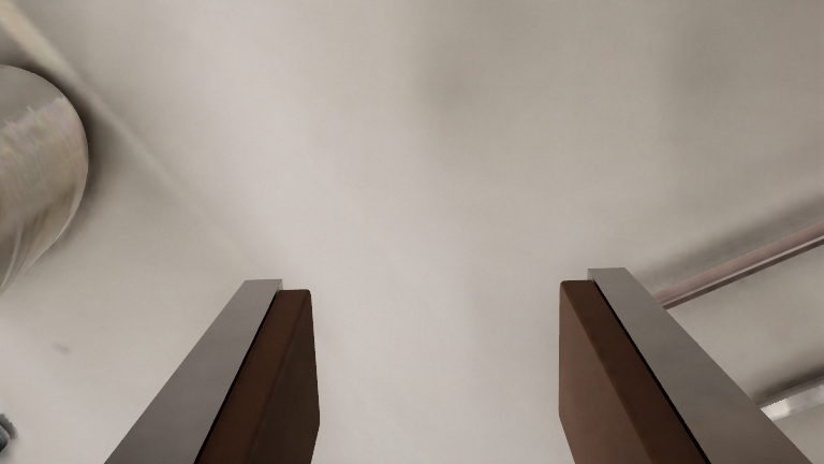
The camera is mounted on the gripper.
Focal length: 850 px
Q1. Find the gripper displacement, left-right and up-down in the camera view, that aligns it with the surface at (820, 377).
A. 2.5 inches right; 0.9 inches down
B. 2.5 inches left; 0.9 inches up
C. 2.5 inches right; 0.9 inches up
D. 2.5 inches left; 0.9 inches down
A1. A

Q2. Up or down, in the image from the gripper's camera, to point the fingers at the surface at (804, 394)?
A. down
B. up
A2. A

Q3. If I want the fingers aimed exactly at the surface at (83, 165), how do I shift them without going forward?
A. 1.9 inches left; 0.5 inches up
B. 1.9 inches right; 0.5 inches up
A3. A

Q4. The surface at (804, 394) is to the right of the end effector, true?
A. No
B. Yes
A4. B

